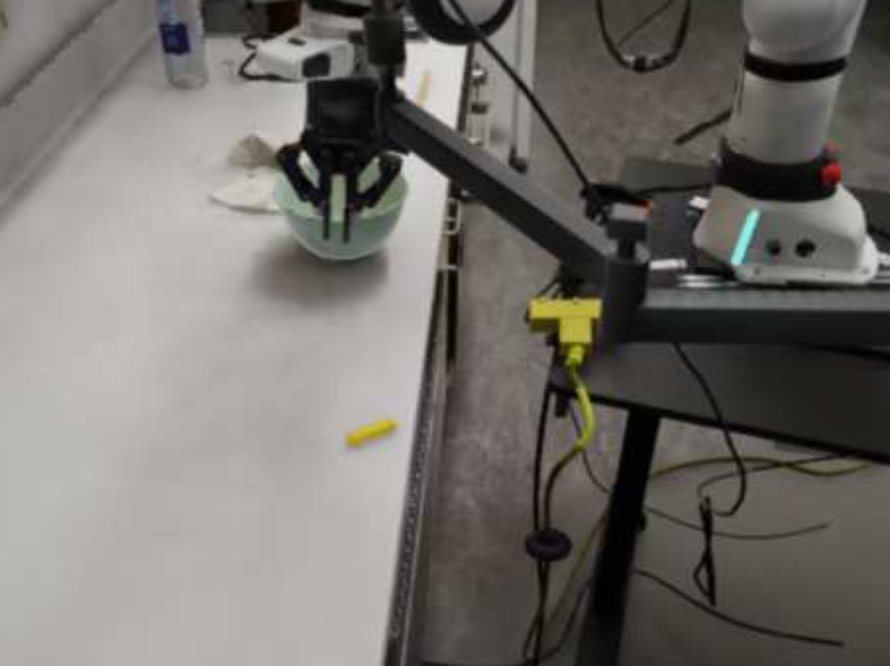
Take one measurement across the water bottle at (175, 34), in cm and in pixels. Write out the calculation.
True span ≈ 7.4 cm
Endpoints: (159, 37), (204, 29)
Apparent span = √((204 − 159)² + (37 − 29)²) = 46 px
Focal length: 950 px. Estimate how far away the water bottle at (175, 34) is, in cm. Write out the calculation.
Depth = focal length × true span / apparent span = 950 × 7.4 / 46 = 152.8 cm
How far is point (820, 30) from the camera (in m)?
0.939
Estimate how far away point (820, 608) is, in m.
1.835
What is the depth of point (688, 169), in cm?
149.1
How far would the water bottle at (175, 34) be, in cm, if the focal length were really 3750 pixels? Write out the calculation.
Depth = focal length × true span / apparent span = 3750 × 7.4 / 46 = 603.3 cm
